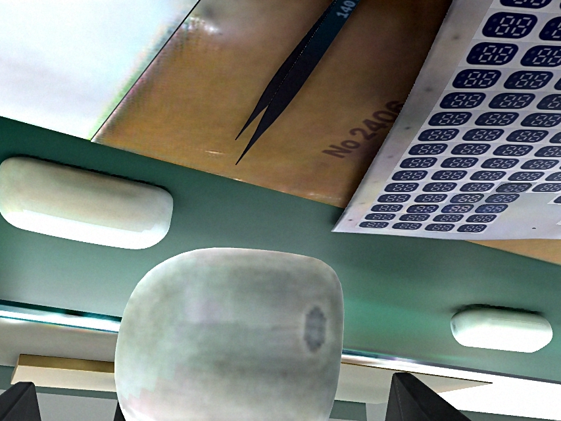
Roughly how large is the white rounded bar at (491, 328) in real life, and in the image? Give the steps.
Actual span ≈ 10.4 cm
Edge pixels: (450, 324), (552, 335)
Span in pixels = √((552 − 450)² + (335 − 324)²) = 103 px
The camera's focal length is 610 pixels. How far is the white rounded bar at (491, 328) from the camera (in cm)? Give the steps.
Distance from the camera = focal length × actual span / span in pixels = 610 × 10.4 / 103 = 61.6 cm
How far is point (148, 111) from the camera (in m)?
0.310
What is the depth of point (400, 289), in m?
0.572
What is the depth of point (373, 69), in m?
0.277
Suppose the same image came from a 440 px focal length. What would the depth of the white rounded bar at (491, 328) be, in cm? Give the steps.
Distance from the camera = focal length × actual span / span in pixels = 440 × 10.4 / 103 = 44.4 cm
